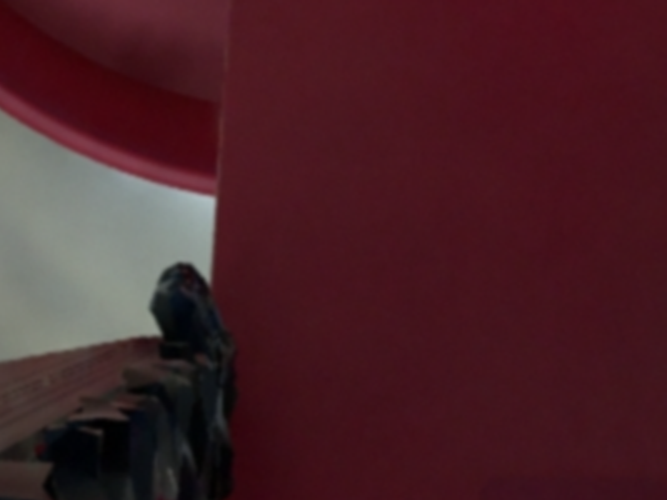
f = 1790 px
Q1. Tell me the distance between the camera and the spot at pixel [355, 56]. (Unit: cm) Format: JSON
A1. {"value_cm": 11.3}

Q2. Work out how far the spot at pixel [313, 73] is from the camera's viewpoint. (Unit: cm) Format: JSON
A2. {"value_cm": 11.2}

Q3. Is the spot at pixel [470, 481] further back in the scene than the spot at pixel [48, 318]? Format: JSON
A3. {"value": false}

